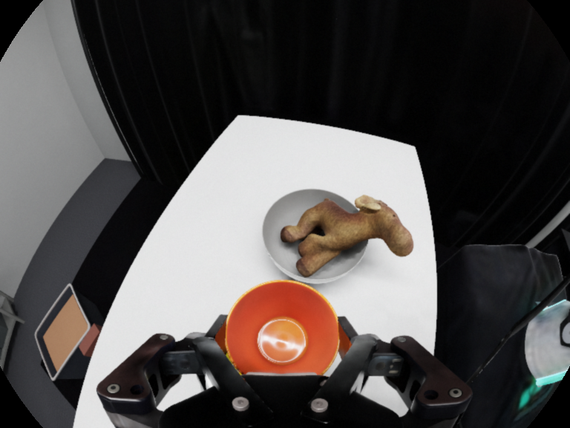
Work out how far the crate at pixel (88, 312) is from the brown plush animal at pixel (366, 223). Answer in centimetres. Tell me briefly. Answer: Straight line: 137.9 cm.
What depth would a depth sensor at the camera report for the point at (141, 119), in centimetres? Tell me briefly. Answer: Estimated at 108.0 cm.
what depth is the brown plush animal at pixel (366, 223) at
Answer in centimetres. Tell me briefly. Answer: 30.4 cm or so.
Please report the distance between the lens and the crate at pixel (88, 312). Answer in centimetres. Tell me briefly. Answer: 78.8 cm, roughly.
